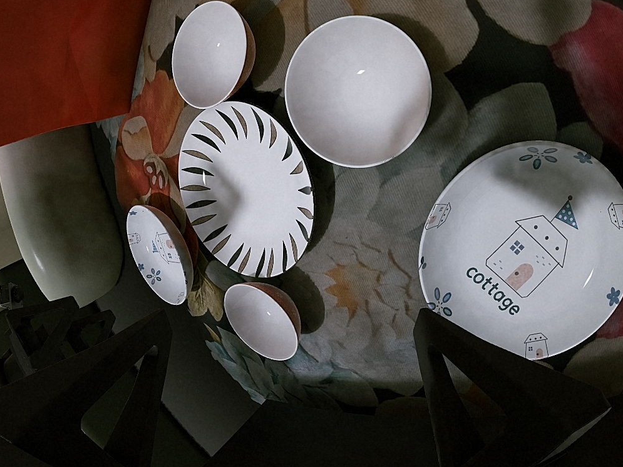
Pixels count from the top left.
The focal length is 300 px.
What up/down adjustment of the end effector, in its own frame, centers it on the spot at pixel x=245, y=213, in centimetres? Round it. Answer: 6 centimetres down
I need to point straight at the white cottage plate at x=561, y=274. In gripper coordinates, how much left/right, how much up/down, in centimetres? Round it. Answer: 22 centimetres to the right and 3 centimetres down
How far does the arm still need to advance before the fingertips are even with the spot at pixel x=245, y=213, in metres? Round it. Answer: 0.24 metres
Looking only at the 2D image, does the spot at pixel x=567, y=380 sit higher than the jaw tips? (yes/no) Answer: No
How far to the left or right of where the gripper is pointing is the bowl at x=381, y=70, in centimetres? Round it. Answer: 7 centimetres to the right
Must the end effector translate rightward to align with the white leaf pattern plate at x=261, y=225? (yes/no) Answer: No
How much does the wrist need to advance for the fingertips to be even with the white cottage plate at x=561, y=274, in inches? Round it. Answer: 2 inches
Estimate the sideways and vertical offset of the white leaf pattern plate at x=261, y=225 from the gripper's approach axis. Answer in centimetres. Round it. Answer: 4 centimetres to the left and 7 centimetres down
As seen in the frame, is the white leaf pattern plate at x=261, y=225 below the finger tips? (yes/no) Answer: No
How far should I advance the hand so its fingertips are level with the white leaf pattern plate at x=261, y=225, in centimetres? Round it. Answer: 22 centimetres
